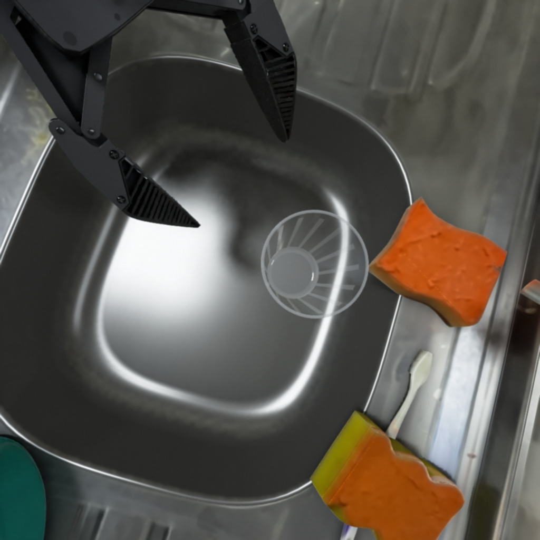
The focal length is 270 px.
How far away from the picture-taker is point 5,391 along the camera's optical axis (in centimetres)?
23.2

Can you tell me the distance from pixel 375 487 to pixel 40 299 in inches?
13.71

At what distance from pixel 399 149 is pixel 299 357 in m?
0.257

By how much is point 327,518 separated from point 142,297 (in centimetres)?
29.1

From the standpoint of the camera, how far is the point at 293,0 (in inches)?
10.51

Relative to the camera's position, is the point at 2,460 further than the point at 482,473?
No

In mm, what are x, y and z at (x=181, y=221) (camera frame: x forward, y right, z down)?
(192, -62, -34)

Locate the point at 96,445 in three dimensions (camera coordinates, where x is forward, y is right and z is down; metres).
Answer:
(0.245, -0.155, 0.157)

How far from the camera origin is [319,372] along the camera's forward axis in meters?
0.337

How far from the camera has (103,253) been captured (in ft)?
1.092

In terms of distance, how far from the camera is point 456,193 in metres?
0.264

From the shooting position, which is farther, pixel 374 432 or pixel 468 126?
pixel 468 126

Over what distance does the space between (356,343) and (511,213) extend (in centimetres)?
19.2

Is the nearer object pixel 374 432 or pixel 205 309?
pixel 374 432

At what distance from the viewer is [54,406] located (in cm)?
26.0

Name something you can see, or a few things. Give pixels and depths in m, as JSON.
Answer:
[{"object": "ribbed glass", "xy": [295, 281], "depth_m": 0.352}, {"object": "orange sponge", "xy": [460, 266], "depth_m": 0.232}]

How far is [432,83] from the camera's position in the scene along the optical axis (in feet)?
0.891

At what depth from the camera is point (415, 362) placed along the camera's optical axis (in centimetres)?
24.0
